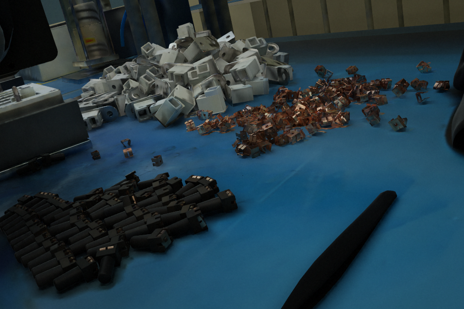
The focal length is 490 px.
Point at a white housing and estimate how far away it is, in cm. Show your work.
Pixel: (173, 112)
Endpoints: (160, 123), (180, 101)
Span in pixels = sqrt((180 - 160)^2 + (123 - 101)^2) = 30 px
Real span: about 3.0 cm
Depth = focal length * real span / span in pixels = 490 * 3.0 / 30 = 49.0 cm
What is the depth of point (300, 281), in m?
0.184
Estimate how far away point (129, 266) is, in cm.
24.2
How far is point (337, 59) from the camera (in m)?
0.586
